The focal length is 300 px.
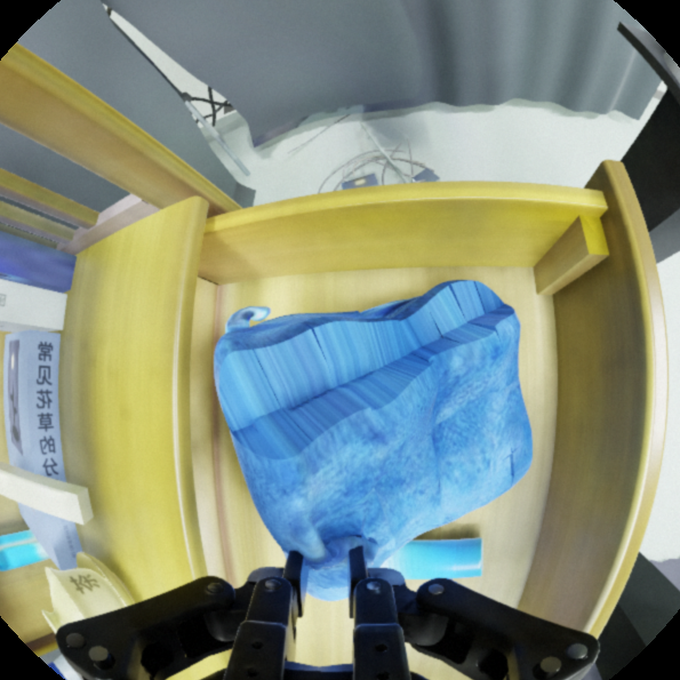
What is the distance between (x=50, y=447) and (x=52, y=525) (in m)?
0.084

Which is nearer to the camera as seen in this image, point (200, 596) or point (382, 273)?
point (200, 596)

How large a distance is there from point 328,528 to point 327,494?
2.1cm

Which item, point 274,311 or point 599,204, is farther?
point 274,311

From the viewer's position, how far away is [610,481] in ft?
0.346

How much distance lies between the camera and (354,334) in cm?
14.1

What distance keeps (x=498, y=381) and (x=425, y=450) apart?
61 mm

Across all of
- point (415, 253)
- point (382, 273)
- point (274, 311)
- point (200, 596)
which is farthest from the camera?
point (274, 311)

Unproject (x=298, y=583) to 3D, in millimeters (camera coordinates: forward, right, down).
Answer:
(78, -14, 82)

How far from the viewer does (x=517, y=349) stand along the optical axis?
16.6cm

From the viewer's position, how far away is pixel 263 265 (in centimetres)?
24.9

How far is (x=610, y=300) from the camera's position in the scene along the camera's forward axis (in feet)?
0.393

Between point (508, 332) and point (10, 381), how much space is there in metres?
0.482

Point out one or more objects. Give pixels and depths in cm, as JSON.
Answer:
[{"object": "slim white carton", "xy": [63, 501], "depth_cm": 15.1}, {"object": "light blue book", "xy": [41, 437], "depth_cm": 17.4}, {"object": "blue folded towel", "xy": [297, 401], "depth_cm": 12.7}]

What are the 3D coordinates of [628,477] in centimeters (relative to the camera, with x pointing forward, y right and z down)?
(9.1, 14.6, 6.9)

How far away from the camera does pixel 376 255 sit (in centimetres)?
22.1

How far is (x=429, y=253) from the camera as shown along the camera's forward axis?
0.210 m

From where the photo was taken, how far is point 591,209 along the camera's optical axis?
114 mm
